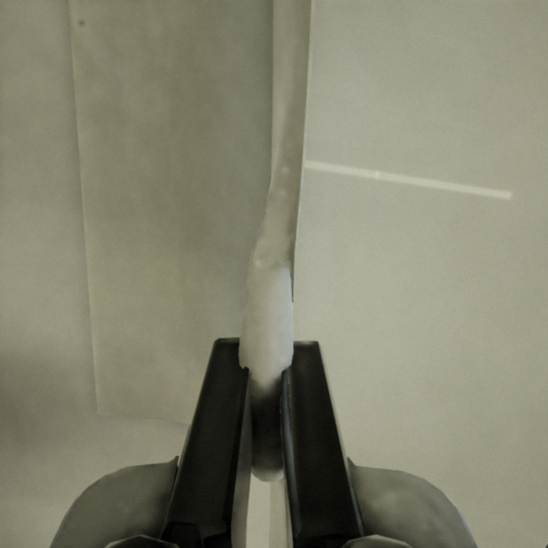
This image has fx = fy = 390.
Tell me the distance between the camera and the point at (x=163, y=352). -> 19.4 centimetres
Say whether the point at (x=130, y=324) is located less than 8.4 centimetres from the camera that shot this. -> No
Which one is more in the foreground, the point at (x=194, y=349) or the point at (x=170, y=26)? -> The point at (x=170, y=26)
